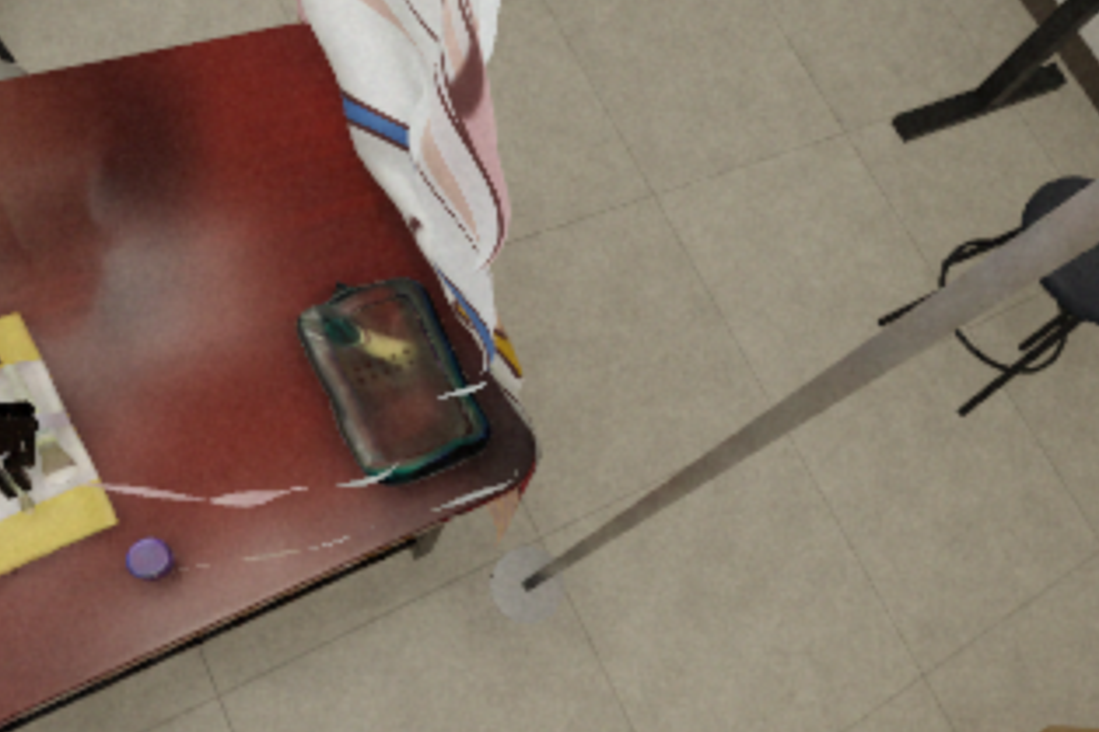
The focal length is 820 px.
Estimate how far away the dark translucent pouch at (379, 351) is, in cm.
84.4
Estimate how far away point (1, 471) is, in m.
0.703
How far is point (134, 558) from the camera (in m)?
0.709
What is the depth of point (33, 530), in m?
0.712
